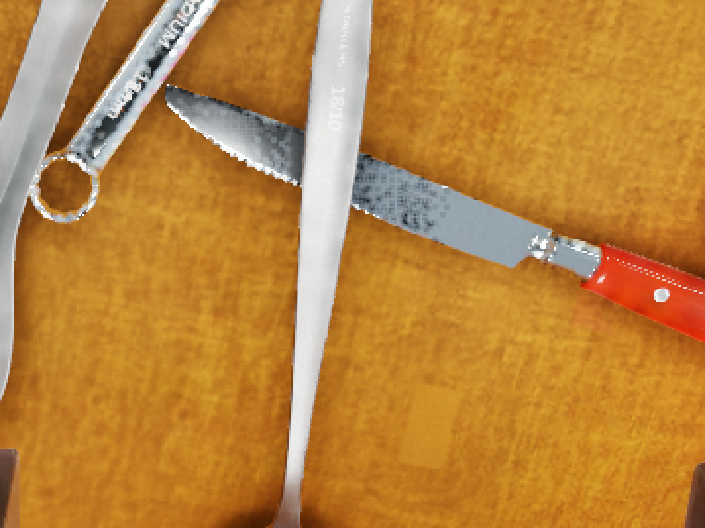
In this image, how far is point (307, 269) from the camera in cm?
31.7

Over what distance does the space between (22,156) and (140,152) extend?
3.2 cm

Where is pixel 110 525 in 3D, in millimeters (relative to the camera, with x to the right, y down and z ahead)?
(-71, 77, 355)

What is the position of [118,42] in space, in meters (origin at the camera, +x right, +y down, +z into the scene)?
(-0.061, -0.058, 0.321)

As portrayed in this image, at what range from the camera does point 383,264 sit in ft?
1.140

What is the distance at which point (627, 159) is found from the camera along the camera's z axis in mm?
352

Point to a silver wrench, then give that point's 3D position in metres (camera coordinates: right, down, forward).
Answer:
(134, 79), at (-0.057, -0.048, 0.317)

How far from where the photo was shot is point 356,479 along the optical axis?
0.363 meters

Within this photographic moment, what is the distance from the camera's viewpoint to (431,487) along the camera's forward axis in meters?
0.367

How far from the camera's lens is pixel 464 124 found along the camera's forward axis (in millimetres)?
342

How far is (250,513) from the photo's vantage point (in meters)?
0.361

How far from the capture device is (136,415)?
13.65 inches

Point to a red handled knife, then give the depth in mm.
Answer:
[381, 185], 337 mm
